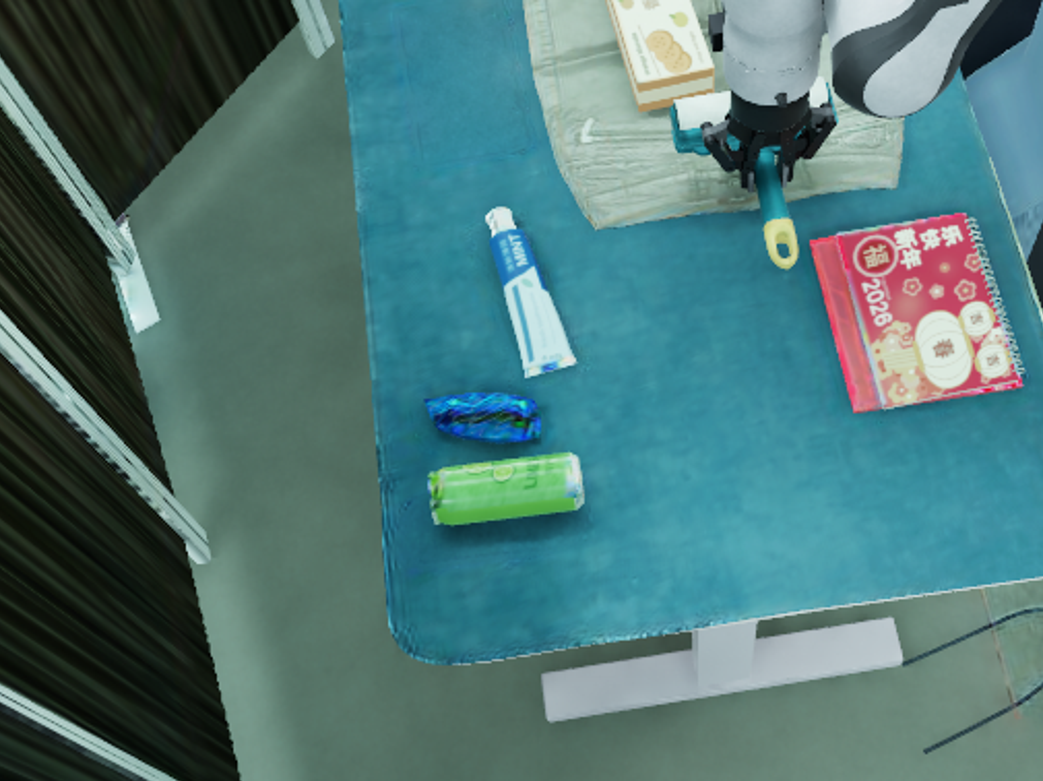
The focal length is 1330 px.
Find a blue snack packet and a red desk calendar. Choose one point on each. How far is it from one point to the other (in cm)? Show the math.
Blue snack packet: pixel (500, 424), depth ≈ 135.3 cm
Red desk calendar: pixel (911, 277), depth ≈ 141.5 cm
Gap in the image plane ≈ 46.0 cm
Depth gap = 141.5 - 135.3 = 6.2 cm
Distance = sqrt(gap in the image plane^2 + depth gap^2) = sqrt(46.0^2 + 6.2^2) = 46.4 cm
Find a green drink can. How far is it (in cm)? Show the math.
Position in the image: (484, 484)
Edges: (430, 498), (582, 479)
Apparent size = sqrt((582 - 430)^2 + (498 - 479)^2) = 153 px
Physical size ≈ 14.9 cm
Depth = focal length * physical size / apparent size = 1330 * 14.9 / 153 = 129.5 cm
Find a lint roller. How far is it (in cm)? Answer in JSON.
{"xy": [773, 203], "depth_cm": 134.3}
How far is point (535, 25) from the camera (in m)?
1.596
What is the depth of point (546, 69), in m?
1.564
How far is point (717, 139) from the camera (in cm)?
130.2
